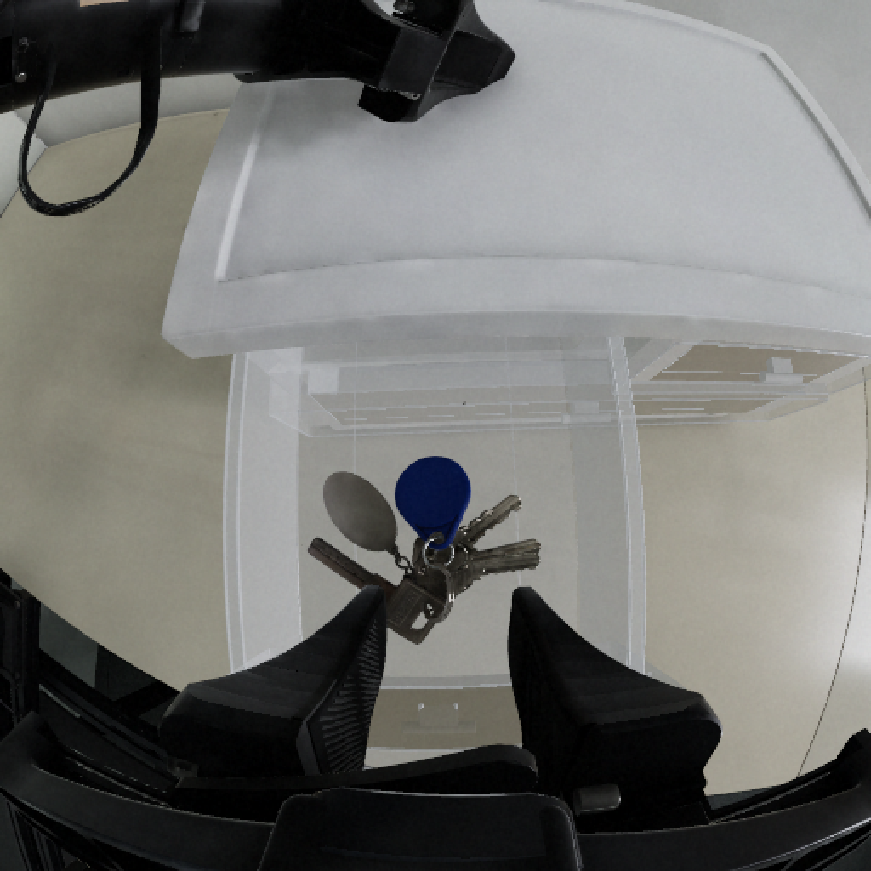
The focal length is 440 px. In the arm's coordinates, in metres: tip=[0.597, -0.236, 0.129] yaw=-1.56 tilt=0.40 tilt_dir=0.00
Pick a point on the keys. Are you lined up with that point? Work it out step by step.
Keys: pixel (358, 511)
Where the gripper would land: (449, 590)
Offset right in the image ≈ -0.040 m
Offset up in the image ≈ 0.029 m
Image right, in the arm's axes = (cos(yaw), sin(yaw)) = (cos(-1.56), sin(-1.56)) = (0.011, -1.000)
Image up, in the arm's axes = (-sin(yaw), cos(yaw)) = (1.000, 0.011)
Move = offset right · image right + offset up · image up = -0.040 · (0.011, -1.000) + 0.029 · (1.000, 0.011) = (0.029, 0.040) m
Goal = tip + move = (0.597, -0.236) + (0.029, 0.040) = (0.626, -0.196) m
Distance to move = √(0.029² + 0.040²) = 0.049 m
Lined up (within 0.02 m)? 0.049 ≥ 0.02, so no
